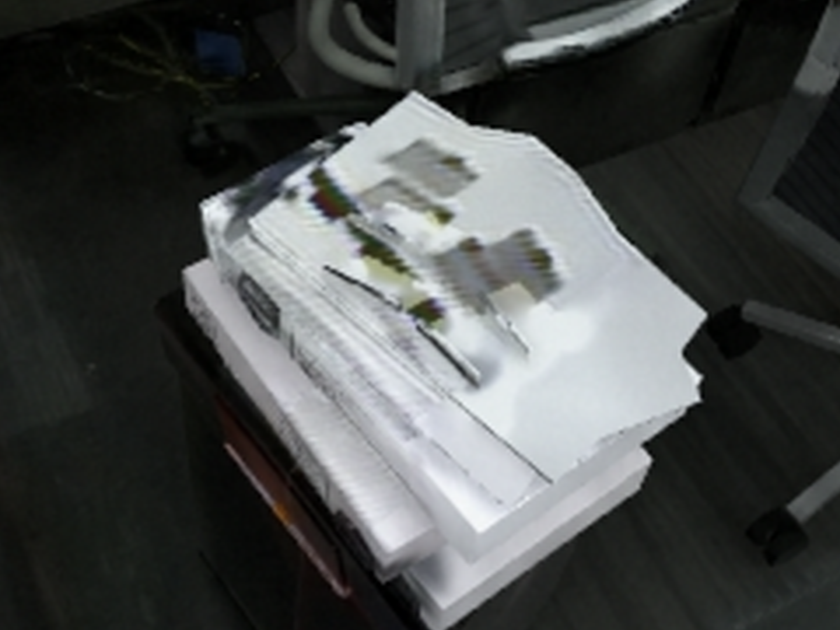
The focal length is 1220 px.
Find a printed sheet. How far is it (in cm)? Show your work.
Location: (470, 236)
Opposite edges: (335, 154), (634, 426)
Size in pixels = √((634 - 335)² + (426 - 154)²) = 404 px
Actual size ≈ 30.5 cm
Depth = focal length · actual size / size in pixels = 1220 · 30.5 / 404 = 92.1 cm
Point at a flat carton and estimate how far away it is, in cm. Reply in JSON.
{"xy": [365, 411], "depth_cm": 83.2}
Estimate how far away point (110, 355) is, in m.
1.633
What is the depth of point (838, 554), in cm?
151.6
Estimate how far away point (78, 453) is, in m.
1.542
